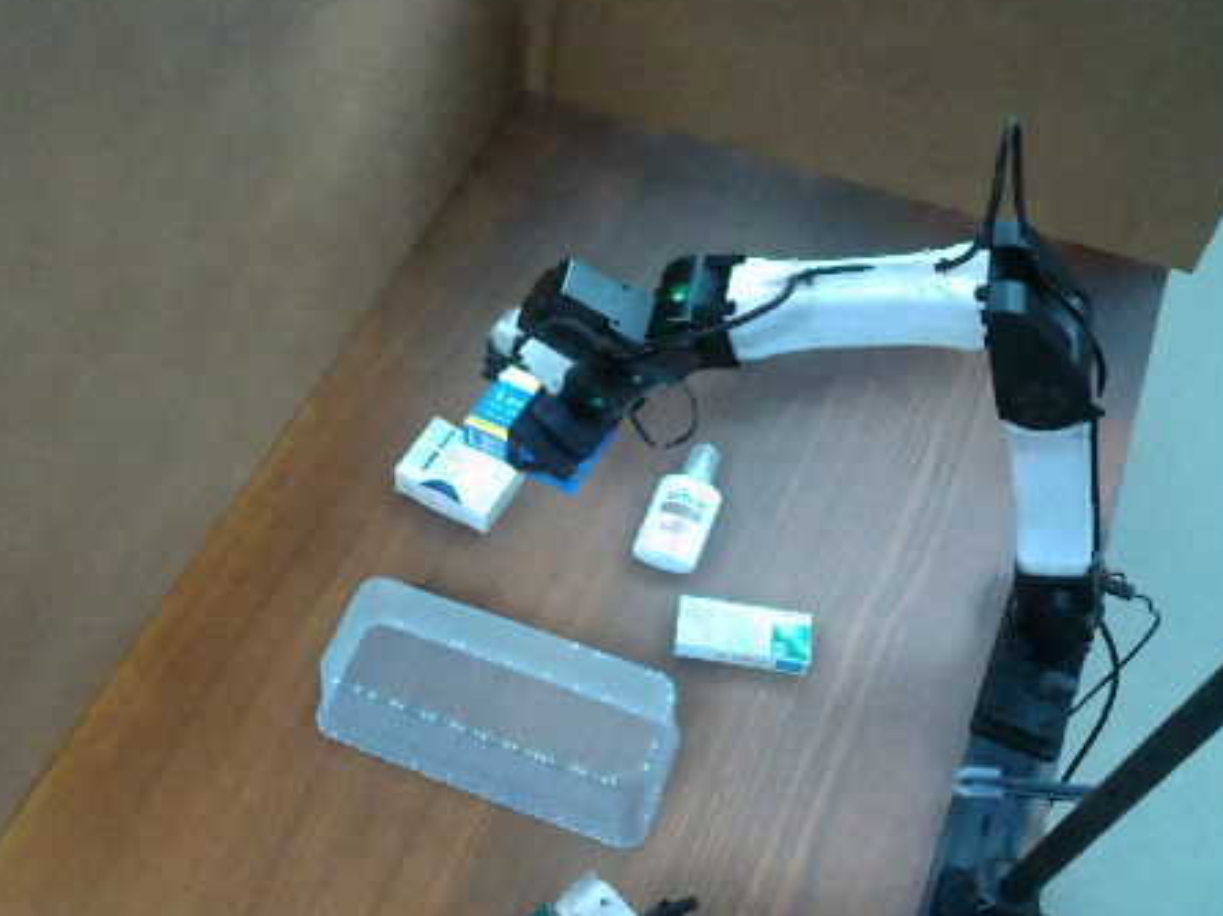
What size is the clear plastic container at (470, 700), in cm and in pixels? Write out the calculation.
Actual size ≈ 31.4 cm
Opposite edges: (326, 648), (668, 770)
Size in pixels = √((668 - 326)² + (770 - 648)²) = 363 px
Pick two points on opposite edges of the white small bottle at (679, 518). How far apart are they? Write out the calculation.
Actual size ≈ 9.9 cm
Opposite edges: (660, 567), (696, 477)
Size in pixels = √((696 - 660)² + (567 - 477)²) = 97 px
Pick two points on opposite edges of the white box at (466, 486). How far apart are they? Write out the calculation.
Actual size ≈ 11.2 cm
Opposite edges: (411, 448), (501, 510)
Size in pixels = √((501 - 411)² + (510 - 448)²) = 109 px
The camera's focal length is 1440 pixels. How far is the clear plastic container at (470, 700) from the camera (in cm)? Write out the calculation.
Distance from the camera = focal length · actual size / size in pixels = 1440 · 31.4 / 363 = 124.6 cm
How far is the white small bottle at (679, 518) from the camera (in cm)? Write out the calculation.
Distance from the camera = focal length · actual size / size in pixels = 1440 · 9.9 / 97 = 147.0 cm
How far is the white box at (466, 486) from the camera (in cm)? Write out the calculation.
Distance from the camera = focal length · actual size / size in pixels = 1440 · 11.2 / 109 = 148.0 cm
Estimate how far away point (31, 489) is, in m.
1.100
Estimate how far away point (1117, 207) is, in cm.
157.9
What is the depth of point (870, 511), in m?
1.431
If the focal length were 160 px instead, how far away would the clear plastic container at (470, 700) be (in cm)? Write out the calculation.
Distance from the camera = focal length · actual size / size in pixels = 160 · 31.4 / 363 = 13.8 cm
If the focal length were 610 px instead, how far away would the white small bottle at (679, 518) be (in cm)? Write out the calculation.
Distance from the camera = focal length · actual size / size in pixels = 610 · 9.9 / 97 = 62.3 cm
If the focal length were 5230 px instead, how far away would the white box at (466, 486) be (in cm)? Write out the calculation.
Distance from the camera = focal length · actual size / size in pixels = 5230 · 11.2 / 109 = 537.4 cm
